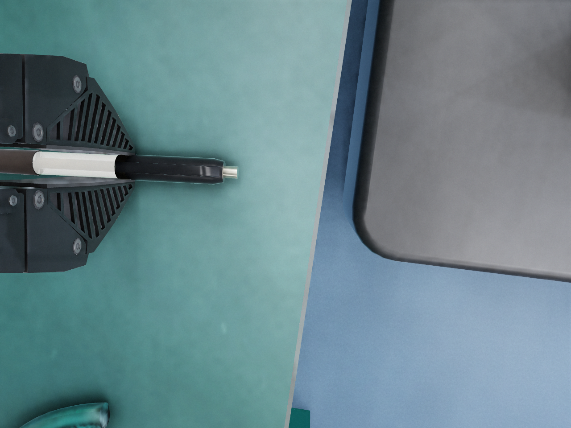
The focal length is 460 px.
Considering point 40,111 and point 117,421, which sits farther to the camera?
point 117,421

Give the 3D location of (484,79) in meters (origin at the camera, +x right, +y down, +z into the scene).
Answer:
(0.261, -0.177, 0.599)

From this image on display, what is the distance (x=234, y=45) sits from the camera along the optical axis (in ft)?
0.65

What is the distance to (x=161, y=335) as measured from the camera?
212mm

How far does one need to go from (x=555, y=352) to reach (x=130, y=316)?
100.6 cm

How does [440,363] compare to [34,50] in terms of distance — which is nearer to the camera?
[34,50]

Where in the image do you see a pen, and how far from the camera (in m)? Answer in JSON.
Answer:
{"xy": [75, 167], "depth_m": 0.194}

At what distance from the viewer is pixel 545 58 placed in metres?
0.59

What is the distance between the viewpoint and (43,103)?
5.24 inches

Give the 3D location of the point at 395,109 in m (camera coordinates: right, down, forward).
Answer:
(0.146, -0.140, 0.609)

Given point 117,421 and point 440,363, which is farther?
point 440,363

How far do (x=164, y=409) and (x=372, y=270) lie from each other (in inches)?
30.77

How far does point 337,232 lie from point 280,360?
2.475 feet

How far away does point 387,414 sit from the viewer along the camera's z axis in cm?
98.9

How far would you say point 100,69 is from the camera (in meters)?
0.20

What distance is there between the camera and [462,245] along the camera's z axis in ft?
2.04

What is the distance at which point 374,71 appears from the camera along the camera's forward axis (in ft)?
2.01

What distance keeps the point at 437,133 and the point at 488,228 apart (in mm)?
146
